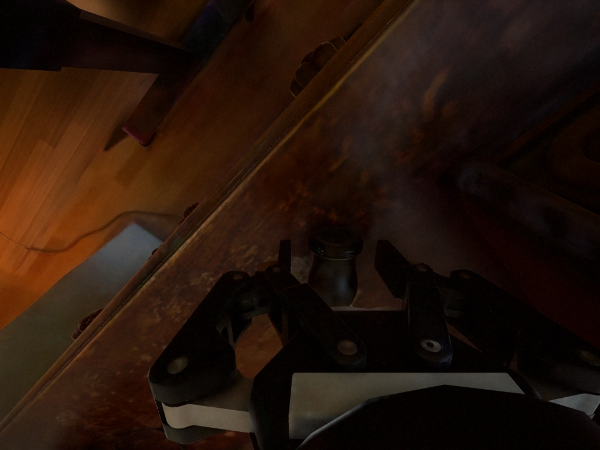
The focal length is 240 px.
Give the depth of the surface at (309, 316) relative to the camera.
A) 7 inches B) 3 inches
Answer:
B
the depth at the surface at (205, 397)?
A) 6 inches B) 3 inches C) 12 inches D) 1 inch
Answer:
B
Please report the distance between the lens and the surface at (47, 53).
A) 8 inches B) 12 inches
Answer:
B
How far off is the surface at (402, 281) from the surface at (536, 57)?
A) 3 inches B) 6 inches
Answer:
B
How far from the camera would you say the surface at (447, 68) is?
A) 3 inches B) 5 inches C) 9 inches D) 14 inches
Answer:
B
Find the distance between the surface at (599, 85) and the camera.
A) 5 inches B) 22 inches C) 11 inches D) 46 inches
Answer:
A
